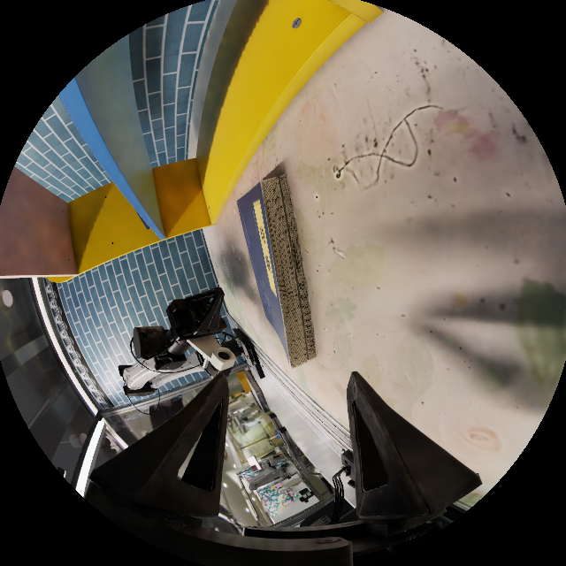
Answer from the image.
estimated depth of the surface at (304, 165): 12.7 cm.
real distance the yellow shelf @ (268, 76) to the surface at (113, 236): 47.8 cm.
the surface at (109, 309) camera distance: 67.2 cm.
viewer distance to the yellow shelf @ (268, 76): 9.5 cm.
the surface at (416, 249) camera depth: 8.0 cm.
the book @ (292, 323) depth estimate: 18.9 cm.
